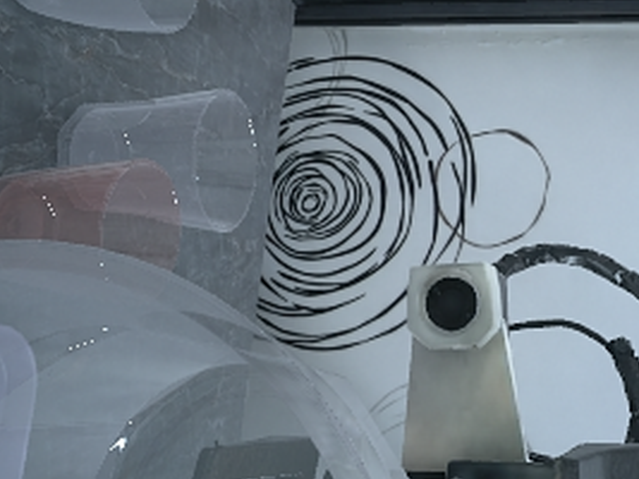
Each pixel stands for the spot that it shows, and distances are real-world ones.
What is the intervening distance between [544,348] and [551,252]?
1.099 feet

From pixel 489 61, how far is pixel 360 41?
146mm

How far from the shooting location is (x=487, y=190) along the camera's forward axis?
2.468 ft

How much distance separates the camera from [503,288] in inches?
12.40

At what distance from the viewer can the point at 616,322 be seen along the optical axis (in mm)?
689

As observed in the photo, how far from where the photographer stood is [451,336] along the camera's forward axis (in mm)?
285

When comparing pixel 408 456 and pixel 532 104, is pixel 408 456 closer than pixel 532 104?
Yes

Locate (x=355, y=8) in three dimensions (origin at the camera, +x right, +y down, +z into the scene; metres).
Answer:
(0.038, -0.246, 0.802)

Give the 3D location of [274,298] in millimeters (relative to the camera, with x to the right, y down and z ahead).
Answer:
(-45, 59, 801)

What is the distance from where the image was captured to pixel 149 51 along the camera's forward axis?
0.539m

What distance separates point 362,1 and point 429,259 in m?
0.289

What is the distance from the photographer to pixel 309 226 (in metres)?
0.804

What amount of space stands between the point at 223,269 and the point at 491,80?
341 millimetres

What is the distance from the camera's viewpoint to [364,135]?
2.645 ft

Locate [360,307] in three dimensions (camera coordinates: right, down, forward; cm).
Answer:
(4.2, 6.8, 76.9)

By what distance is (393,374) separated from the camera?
2.444ft

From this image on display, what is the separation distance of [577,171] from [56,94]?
0.489 m

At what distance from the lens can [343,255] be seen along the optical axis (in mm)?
786

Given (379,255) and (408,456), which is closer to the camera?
(408,456)

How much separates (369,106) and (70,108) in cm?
40.5
